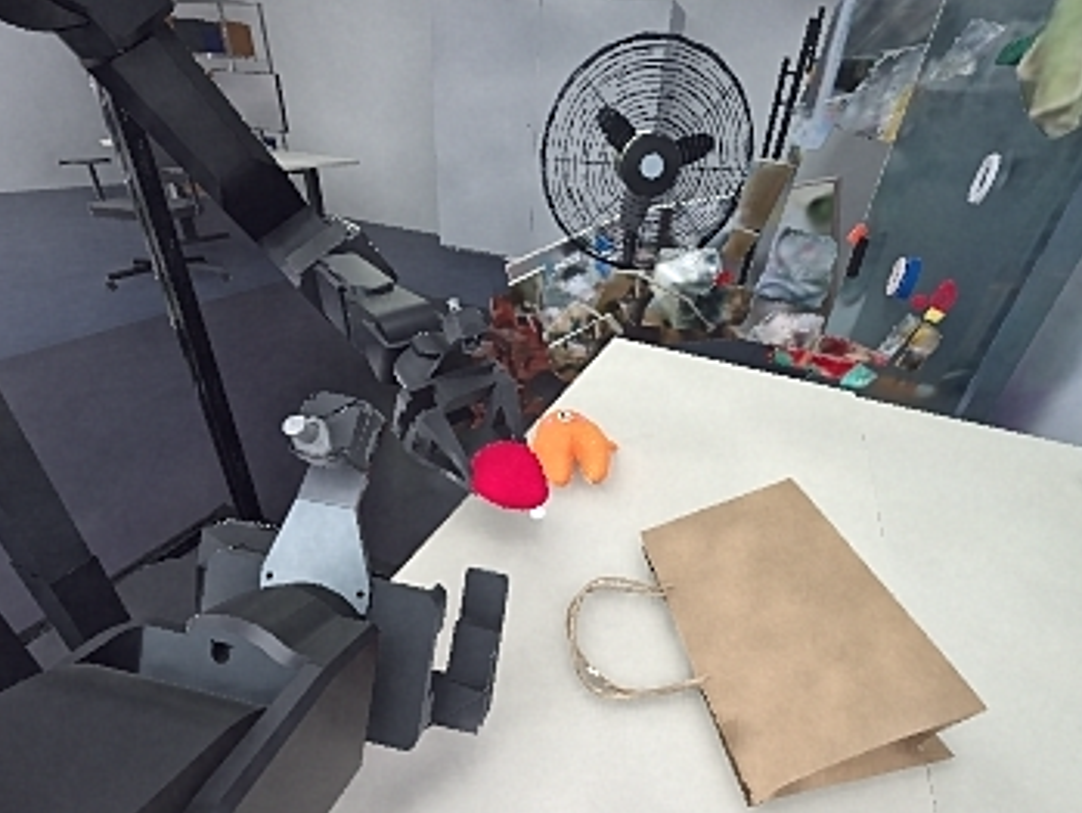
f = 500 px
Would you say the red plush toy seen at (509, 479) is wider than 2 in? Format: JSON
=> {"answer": true}
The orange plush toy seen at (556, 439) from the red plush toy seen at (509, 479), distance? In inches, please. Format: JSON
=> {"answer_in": 6.0}
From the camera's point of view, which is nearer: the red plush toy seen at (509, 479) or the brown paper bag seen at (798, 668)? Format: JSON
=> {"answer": "brown paper bag"}
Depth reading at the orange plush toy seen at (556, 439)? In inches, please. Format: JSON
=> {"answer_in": 21.6}
